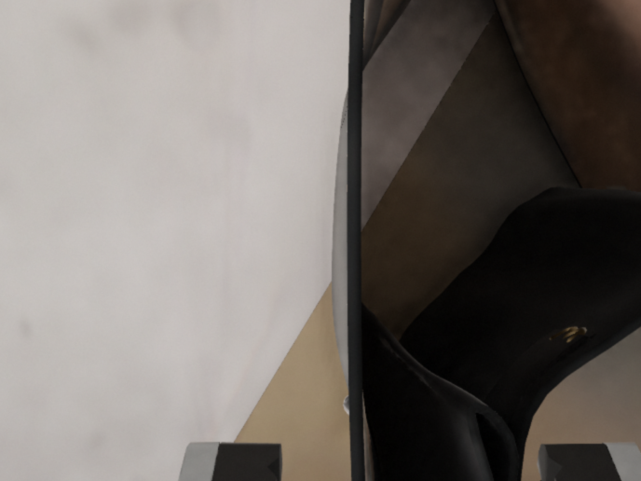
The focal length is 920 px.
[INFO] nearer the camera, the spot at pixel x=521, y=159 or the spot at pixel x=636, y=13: The spot at pixel x=636, y=13
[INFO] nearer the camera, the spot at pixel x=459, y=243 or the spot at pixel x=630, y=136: The spot at pixel x=630, y=136
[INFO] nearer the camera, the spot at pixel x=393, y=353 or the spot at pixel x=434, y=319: The spot at pixel x=393, y=353
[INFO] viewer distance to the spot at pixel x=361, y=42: 19.4 cm
